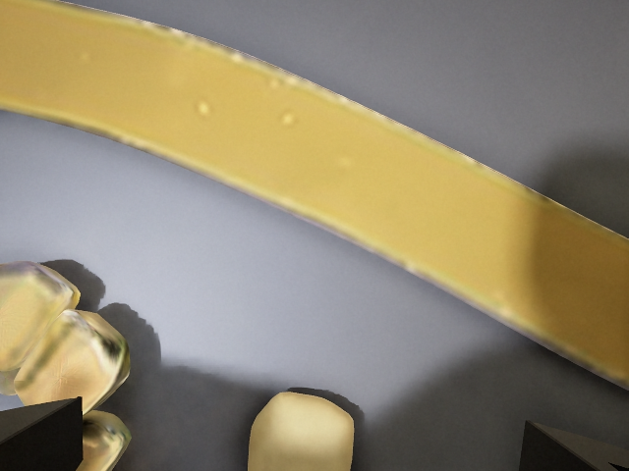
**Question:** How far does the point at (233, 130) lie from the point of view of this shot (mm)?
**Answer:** Its depth is about 149 mm.

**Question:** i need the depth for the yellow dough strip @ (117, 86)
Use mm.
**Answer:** Estimated at 149 mm.

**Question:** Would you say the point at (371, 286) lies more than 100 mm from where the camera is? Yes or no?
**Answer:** Yes

